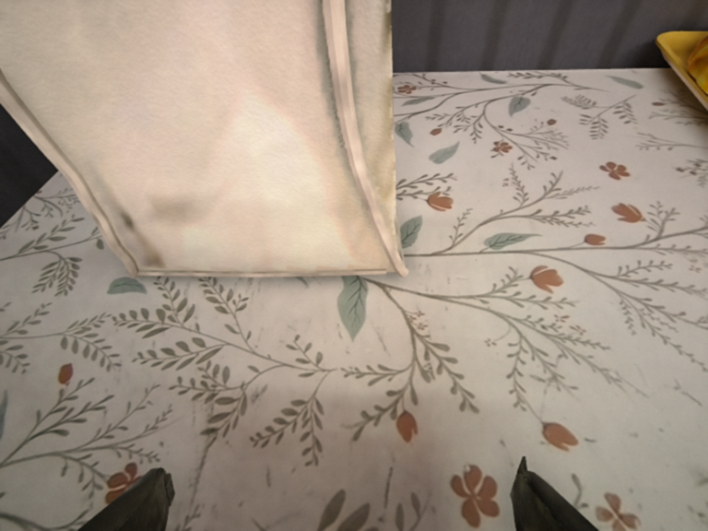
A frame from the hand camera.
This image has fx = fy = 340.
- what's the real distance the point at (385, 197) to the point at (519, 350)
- approx. 4 inches
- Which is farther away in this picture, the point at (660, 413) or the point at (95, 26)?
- the point at (660, 413)
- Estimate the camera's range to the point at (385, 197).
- approx. 5 inches
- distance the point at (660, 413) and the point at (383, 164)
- approx. 6 inches
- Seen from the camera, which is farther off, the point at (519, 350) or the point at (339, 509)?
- the point at (519, 350)
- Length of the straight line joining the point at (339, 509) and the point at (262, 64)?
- approx. 6 inches
